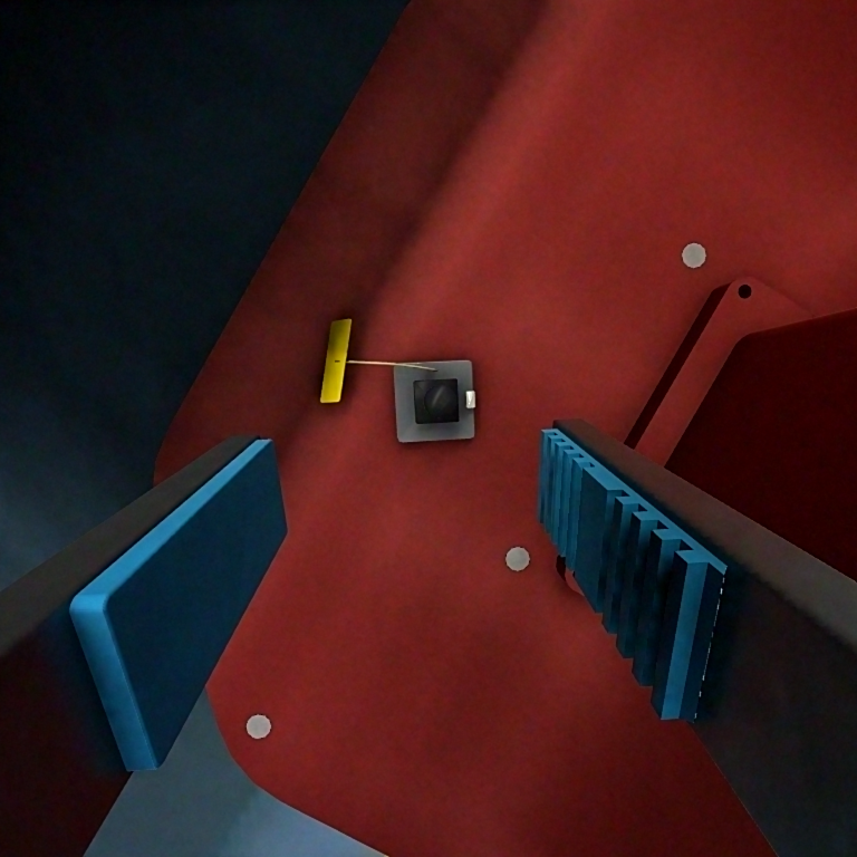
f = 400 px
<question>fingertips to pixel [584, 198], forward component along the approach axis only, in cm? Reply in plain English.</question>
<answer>About 14.2 cm.</answer>
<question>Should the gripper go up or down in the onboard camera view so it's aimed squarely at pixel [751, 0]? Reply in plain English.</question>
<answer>Direction: up.</answer>
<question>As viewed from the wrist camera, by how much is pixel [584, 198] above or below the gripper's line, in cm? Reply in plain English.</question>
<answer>Roughly 8.7 cm up.</answer>
